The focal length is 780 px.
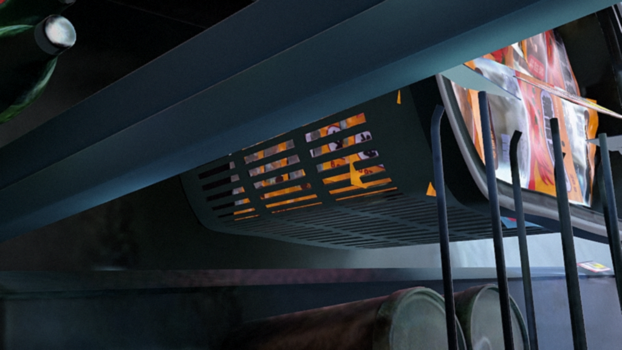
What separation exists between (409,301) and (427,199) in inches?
5.13

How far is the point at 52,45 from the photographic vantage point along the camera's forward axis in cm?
51.4

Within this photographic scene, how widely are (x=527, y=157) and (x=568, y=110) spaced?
0.158 m

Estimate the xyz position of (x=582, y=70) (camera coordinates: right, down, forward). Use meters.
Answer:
(0.347, -0.133, 0.994)

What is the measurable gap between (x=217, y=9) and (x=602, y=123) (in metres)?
0.495

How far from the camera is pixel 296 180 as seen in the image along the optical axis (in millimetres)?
758

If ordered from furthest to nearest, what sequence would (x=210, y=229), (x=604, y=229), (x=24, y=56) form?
(x=210, y=229) → (x=604, y=229) → (x=24, y=56)

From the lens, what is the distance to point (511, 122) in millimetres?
771

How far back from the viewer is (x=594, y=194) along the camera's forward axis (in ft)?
3.128

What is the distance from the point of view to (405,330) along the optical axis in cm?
59.3

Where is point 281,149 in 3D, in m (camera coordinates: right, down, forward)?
(-0.032, -0.028, 0.841)

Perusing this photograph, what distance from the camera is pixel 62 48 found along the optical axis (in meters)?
0.517

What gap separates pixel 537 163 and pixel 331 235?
258mm

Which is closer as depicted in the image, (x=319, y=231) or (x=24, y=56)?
(x=24, y=56)

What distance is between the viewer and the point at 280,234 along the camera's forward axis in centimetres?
94.2

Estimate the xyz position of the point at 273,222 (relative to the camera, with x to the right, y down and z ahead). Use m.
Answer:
(-0.042, 0.052, 0.852)

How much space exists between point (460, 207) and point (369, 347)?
0.224 meters

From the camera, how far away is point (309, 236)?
956 mm

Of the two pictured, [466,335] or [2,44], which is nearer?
[2,44]

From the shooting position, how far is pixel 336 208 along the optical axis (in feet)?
2.498

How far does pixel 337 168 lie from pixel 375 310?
16.1 centimetres

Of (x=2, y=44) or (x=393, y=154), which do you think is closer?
(x=2, y=44)

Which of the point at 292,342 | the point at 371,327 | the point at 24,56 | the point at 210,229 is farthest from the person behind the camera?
the point at 210,229
